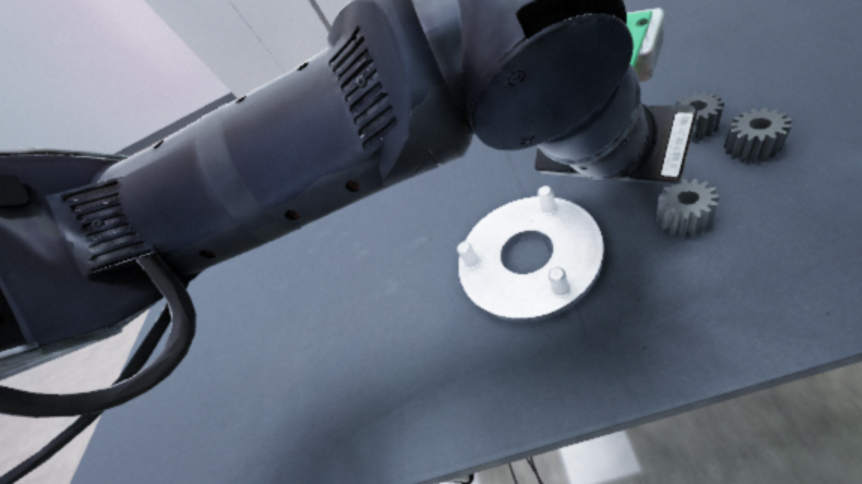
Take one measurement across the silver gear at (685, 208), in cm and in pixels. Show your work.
Physical size: about 4.6 cm
Edges: (679, 233), (694, 178)
Size in the image = sqrt((694 - 679)^2 + (233 - 178)^2) = 57 px
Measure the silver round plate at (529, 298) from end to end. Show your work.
Physical size: about 13.5 cm
Edges: (466, 292), (598, 226)
Size in the image = sqrt((598 - 466)^2 + (292 - 226)^2) = 148 px
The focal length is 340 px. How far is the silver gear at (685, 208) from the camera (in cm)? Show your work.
Depth = focal length * physical size / size in the image = 340 * 4.6 / 57 = 27.4 cm
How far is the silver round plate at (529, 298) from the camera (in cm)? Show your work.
Depth = focal length * physical size / size in the image = 340 * 13.5 / 148 = 31.0 cm
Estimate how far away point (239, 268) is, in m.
0.483
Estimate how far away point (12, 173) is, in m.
0.136
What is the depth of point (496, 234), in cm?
34.8
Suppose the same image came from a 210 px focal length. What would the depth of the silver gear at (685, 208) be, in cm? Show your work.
Depth = focal length * physical size / size in the image = 210 * 4.6 / 57 = 16.9 cm
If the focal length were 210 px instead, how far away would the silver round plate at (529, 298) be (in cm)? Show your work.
Depth = focal length * physical size / size in the image = 210 * 13.5 / 148 = 19.2 cm
